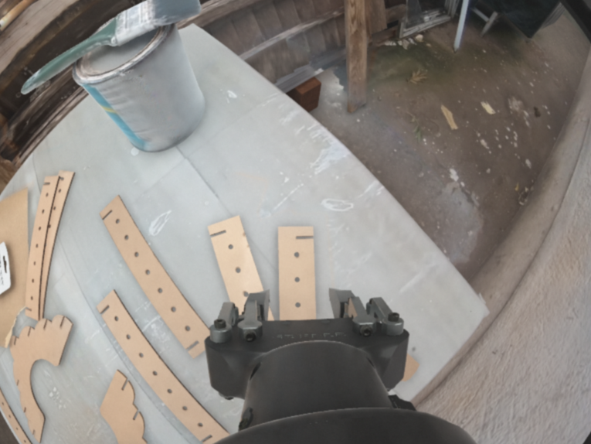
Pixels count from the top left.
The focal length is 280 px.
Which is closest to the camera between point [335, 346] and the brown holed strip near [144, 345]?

Point [335, 346].

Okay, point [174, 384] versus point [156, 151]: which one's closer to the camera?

Point [174, 384].

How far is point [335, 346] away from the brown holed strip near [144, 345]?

24.8 cm.

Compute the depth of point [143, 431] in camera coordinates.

21.5 cm.

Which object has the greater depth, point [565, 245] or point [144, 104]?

Point [565, 245].

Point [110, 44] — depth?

16.3 cm.

